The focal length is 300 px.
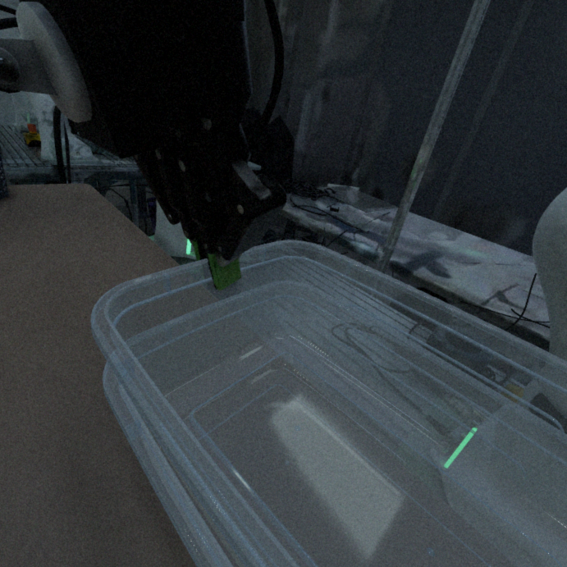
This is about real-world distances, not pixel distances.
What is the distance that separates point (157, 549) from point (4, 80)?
265 mm

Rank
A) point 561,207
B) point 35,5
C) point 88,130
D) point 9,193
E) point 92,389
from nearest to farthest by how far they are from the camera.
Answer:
point 35,5 < point 88,130 < point 561,207 < point 92,389 < point 9,193

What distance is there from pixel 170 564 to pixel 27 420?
17.0cm

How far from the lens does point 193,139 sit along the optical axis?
0.531 feet

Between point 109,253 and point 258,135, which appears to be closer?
point 109,253

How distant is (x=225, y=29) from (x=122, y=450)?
29.4 centimetres

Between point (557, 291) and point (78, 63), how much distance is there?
1.165ft

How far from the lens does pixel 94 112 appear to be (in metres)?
0.130

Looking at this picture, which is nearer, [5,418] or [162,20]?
[162,20]

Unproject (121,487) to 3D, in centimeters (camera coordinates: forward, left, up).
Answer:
(22.7, 12.2, -15.4)

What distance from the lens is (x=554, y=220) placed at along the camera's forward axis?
250 mm

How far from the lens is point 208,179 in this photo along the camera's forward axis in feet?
0.561

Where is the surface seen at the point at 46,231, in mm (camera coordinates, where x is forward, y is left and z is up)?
(545, 422, 92)

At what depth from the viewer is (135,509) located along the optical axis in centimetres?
21.7

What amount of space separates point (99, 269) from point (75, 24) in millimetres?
426

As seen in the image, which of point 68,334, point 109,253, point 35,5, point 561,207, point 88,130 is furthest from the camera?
point 109,253

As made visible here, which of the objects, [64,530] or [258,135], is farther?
[258,135]

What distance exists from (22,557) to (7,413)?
4.71 inches

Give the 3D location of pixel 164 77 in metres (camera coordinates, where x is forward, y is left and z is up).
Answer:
(0.132, 0.051, 0.088)

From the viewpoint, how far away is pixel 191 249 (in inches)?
30.93

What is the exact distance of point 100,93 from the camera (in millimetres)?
121

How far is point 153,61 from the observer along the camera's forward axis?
0.419 feet

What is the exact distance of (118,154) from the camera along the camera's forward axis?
0.446 ft
